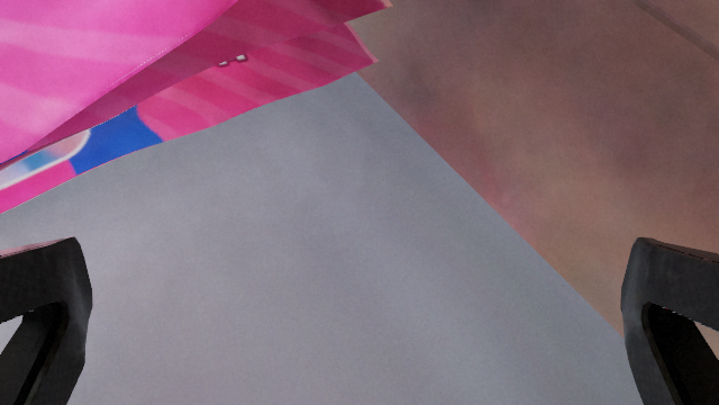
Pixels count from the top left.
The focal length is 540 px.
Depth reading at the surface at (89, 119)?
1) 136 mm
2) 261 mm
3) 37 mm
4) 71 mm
1
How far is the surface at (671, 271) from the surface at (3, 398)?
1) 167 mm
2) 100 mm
2
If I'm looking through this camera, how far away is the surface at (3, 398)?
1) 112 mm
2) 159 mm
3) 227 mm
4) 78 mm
4
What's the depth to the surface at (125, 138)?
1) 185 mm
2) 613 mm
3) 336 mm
1
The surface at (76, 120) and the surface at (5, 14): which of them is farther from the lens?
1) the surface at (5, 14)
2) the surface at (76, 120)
2
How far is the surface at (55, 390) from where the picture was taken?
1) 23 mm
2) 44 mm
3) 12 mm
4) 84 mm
4
